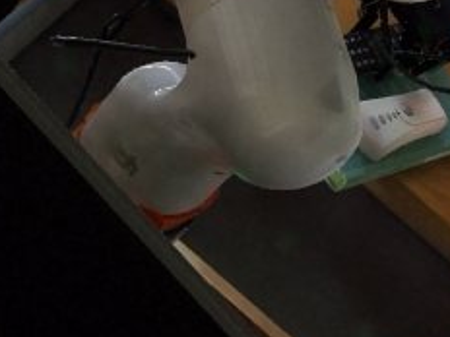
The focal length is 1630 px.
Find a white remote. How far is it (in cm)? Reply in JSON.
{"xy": [423, 119], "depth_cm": 171.7}
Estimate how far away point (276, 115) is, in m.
1.101
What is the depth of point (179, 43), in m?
1.993
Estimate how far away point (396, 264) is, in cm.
197.4
